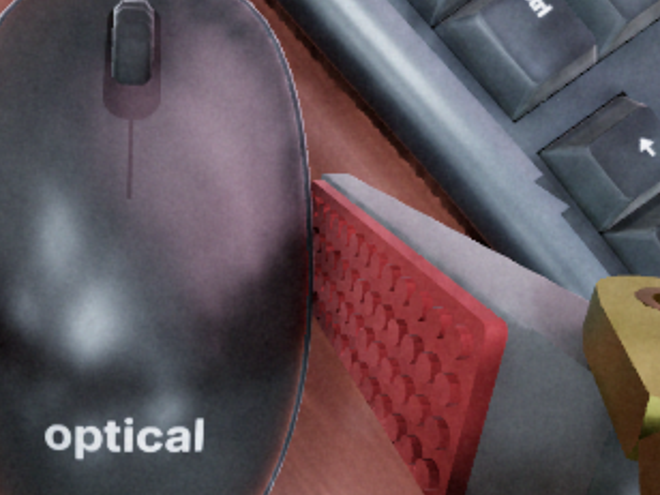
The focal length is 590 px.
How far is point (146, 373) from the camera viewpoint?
0.073 m

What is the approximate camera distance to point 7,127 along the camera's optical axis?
76mm

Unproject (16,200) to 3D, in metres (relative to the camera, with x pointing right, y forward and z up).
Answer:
(-0.043, 0.073, 0.007)

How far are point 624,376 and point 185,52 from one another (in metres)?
0.073

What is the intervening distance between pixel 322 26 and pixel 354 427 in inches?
3.23

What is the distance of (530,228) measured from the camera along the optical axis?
0.130 m

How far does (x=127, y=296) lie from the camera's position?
0.073m

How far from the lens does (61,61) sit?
8.2 cm

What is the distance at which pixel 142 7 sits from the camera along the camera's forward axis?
85 mm

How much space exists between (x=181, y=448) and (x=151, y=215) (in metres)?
0.032

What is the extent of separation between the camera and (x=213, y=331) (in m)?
0.078

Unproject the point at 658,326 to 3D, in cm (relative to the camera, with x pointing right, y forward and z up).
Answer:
(1.9, 4.6, -0.5)

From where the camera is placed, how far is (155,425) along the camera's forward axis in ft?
0.242
